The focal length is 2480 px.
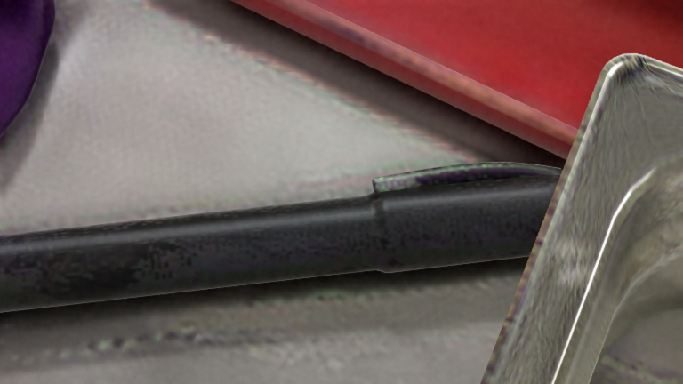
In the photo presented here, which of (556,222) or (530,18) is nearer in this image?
(556,222)

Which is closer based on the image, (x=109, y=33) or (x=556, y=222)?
(x=556, y=222)

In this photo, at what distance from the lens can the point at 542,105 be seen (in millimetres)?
562

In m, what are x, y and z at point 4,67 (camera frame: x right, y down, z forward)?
(-0.075, -0.028, 0.554)

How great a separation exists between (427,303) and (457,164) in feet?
0.104

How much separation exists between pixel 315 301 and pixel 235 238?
26 millimetres

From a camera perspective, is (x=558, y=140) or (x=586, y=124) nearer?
(x=586, y=124)

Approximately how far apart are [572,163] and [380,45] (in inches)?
4.47

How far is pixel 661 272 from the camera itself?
0.490 meters

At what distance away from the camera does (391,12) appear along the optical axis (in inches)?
22.41

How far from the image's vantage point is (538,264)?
452 millimetres

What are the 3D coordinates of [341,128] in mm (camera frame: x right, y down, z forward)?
(0, -15, 571)

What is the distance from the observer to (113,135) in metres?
0.567

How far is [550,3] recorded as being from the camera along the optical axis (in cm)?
57.3

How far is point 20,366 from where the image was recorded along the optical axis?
542 millimetres

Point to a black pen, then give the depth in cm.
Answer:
[33,262], 53.5 cm

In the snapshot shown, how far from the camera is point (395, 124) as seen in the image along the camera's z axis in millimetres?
572

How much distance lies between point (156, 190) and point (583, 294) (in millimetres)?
142
